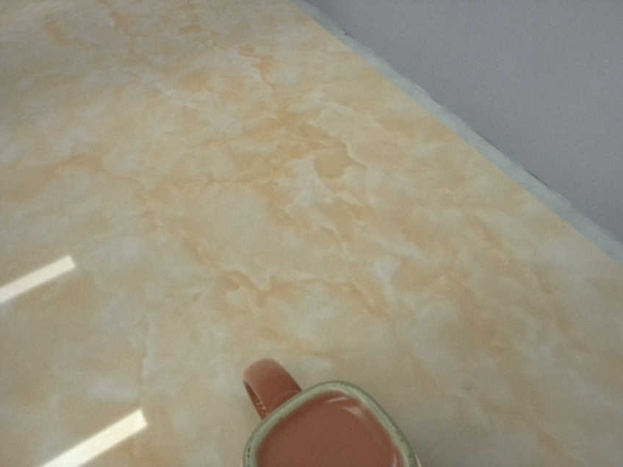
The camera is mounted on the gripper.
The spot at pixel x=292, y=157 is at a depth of 36.3 centimeters.
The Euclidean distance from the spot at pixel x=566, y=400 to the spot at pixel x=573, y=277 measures 7.0 centimeters.
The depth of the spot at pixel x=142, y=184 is 35.6 centimeters.
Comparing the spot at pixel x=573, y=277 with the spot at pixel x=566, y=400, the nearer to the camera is the spot at pixel x=566, y=400.
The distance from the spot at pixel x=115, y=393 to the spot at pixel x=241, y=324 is 6.7 centimeters.
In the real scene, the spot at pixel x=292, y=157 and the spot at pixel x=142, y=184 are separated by 9.7 centimeters, point to point.
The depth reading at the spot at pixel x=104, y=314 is 29.5 centimeters.
